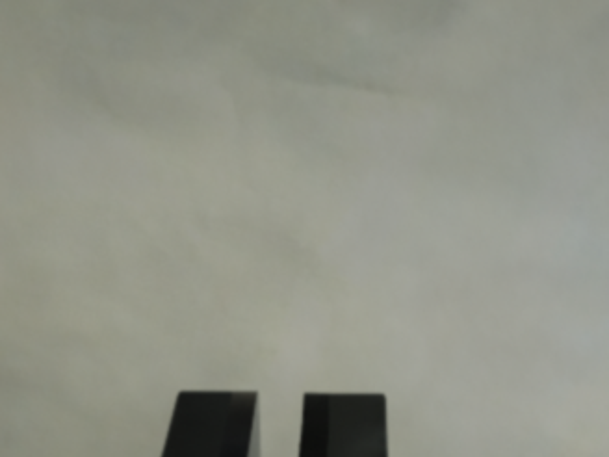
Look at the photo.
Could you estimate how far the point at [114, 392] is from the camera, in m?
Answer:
0.268
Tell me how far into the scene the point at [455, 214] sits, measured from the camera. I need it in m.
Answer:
0.250
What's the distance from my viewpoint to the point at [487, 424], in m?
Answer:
0.266
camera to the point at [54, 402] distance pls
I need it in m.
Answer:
0.269
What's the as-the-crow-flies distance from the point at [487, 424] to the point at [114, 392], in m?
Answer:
0.073
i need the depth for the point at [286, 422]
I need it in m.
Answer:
0.269
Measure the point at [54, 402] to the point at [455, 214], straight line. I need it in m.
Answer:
0.087
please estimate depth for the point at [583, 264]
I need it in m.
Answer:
0.251
